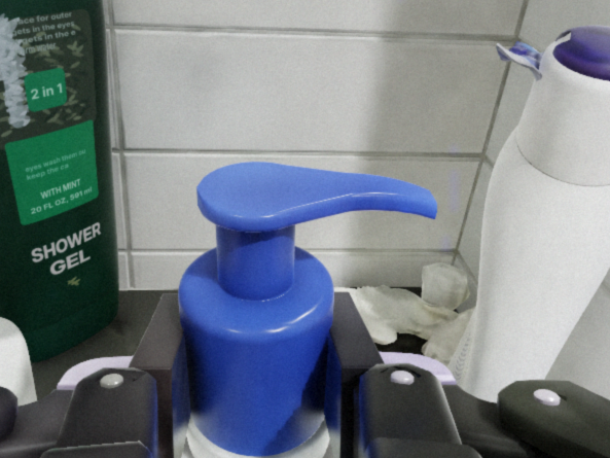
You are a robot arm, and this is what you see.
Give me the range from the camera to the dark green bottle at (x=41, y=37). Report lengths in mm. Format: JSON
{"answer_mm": 241}
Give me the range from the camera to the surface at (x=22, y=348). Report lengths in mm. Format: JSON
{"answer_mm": 193}
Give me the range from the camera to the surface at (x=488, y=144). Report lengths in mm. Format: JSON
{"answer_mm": 373}
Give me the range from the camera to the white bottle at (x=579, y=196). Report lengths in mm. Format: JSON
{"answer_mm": 160}
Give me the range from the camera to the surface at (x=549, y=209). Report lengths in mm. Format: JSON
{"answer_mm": 162}
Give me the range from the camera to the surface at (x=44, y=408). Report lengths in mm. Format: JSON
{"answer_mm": 85}
